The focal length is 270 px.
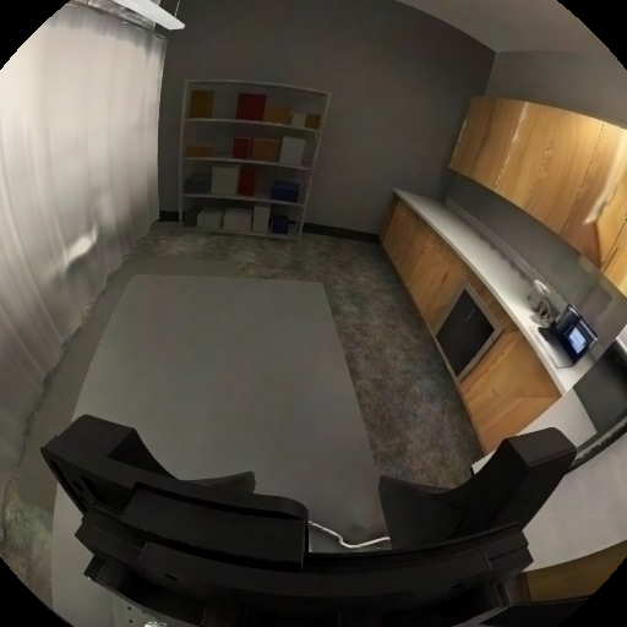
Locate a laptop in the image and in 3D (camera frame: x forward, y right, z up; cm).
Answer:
(574,333), at (112.2, 159.5, -12.3)

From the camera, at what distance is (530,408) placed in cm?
117.2

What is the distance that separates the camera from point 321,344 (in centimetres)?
68.1

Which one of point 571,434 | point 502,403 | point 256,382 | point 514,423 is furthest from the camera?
point 502,403

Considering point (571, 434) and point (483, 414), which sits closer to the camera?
point (571, 434)

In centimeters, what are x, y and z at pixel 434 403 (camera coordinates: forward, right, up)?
(182.0, 89.5, -66.8)

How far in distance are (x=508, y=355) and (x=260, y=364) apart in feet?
5.23

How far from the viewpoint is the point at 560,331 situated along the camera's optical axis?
1227mm

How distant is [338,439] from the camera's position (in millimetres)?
499

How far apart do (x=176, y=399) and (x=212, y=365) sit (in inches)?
4.50

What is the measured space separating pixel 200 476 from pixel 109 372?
0.31 metres

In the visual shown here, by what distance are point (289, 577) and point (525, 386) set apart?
5.915ft

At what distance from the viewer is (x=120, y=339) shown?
554 mm

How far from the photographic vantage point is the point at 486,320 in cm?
164.0

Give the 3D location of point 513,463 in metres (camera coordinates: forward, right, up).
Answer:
(0.041, 0.042, -0.032)

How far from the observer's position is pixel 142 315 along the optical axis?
627mm

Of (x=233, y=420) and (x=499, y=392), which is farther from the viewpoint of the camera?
(x=499, y=392)

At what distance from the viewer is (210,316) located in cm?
67.6
